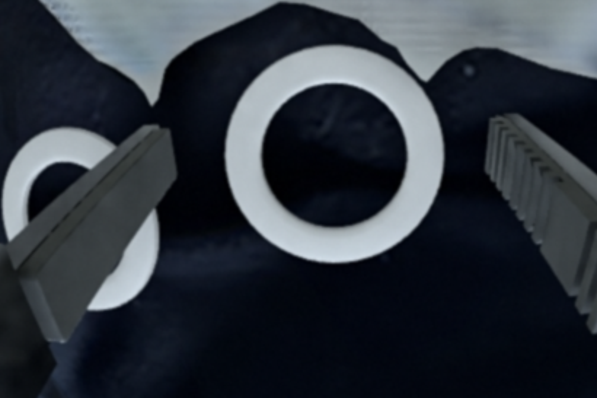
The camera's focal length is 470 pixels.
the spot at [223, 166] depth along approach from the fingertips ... 22 mm
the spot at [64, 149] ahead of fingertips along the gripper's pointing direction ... 19 mm
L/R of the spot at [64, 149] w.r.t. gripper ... left
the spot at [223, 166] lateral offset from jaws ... left by 29 mm
